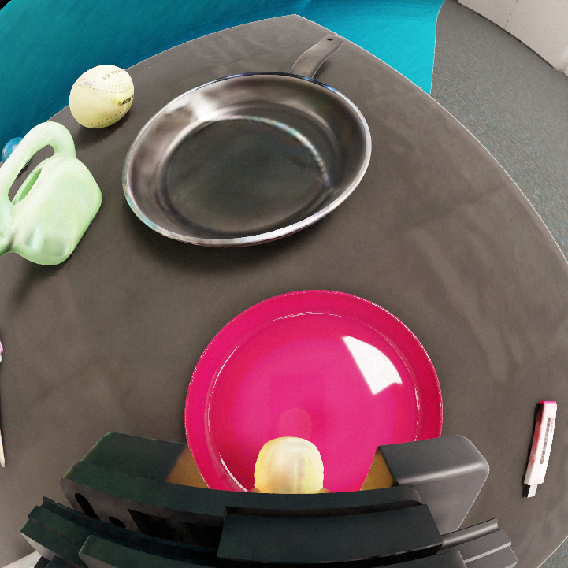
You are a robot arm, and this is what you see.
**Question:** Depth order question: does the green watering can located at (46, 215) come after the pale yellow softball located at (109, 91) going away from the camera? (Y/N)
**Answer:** N

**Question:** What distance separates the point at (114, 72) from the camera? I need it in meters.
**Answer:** 0.255 m

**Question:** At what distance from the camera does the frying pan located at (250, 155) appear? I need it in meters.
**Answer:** 0.272 m

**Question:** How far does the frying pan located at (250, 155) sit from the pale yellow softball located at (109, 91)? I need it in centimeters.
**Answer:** 21.8 cm

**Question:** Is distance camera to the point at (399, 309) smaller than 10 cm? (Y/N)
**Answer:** N

